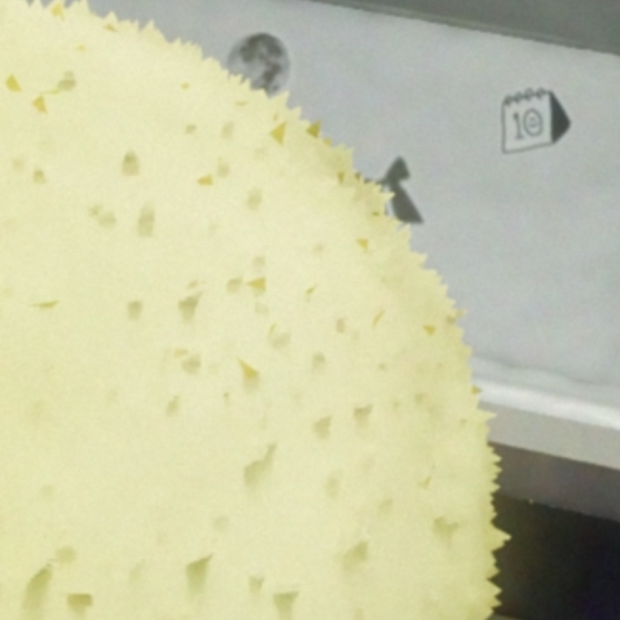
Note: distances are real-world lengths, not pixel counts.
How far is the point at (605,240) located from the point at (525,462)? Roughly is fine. 15 cm
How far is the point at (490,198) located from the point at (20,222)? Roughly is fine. 60 cm
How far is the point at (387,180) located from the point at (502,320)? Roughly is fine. 12 cm
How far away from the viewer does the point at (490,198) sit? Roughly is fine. 67 cm
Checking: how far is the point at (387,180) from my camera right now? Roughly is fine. 68 cm
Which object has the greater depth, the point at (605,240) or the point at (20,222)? the point at (605,240)
